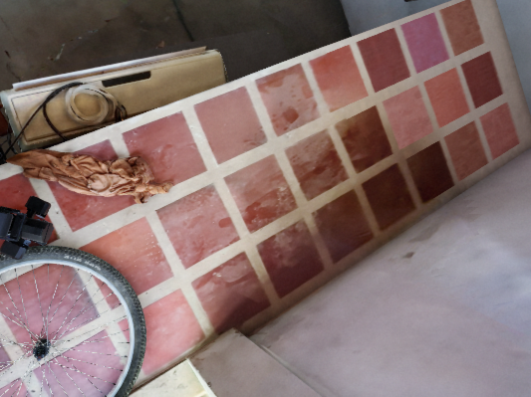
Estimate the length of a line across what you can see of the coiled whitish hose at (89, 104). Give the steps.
True size ~ 19.5 cm
Opposite edges: (66, 104), (118, 104)
Size in pixels = 118 - 66 = 52 px
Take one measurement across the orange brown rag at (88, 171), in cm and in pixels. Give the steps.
True size ~ 13.3 cm
Opposite edges: (85, 193), (92, 155)
Size in pixels = sqrt((92 - 85)**2 + (193 - 155)**2) = 39 px
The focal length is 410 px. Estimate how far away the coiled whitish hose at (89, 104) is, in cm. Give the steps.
Depth = focal length * true size / size in pixels = 410 * 19.5 / 52 = 153.8 cm
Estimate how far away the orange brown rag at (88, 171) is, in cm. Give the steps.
Depth = focal length * true size / size in pixels = 410 * 13.3 / 39 = 139.8 cm
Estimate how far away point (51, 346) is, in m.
1.329
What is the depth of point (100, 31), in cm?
247.9
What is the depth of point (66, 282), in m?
1.351
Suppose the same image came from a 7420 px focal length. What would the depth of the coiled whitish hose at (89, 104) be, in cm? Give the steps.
Depth = focal length * true size / size in pixels = 7420 * 19.5 / 52 = 2782.5 cm
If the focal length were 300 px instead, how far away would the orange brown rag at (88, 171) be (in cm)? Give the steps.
Depth = focal length * true size / size in pixels = 300 * 13.3 / 39 = 102.3 cm
